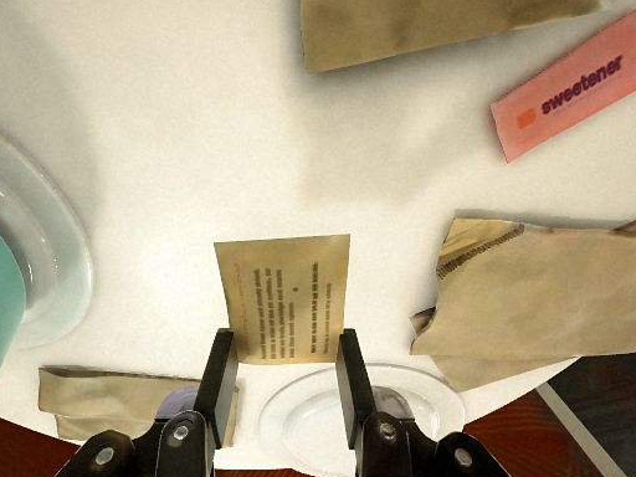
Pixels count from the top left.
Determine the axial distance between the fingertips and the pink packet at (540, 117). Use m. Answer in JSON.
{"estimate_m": 0.054}
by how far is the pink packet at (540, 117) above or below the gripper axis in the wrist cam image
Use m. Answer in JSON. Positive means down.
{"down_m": -0.087}
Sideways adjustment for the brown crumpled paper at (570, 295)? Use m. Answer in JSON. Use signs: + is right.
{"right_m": 0.172}
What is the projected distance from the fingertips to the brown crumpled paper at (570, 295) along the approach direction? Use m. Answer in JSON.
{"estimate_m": 0.049}
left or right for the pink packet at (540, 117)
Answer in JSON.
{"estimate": "right"}
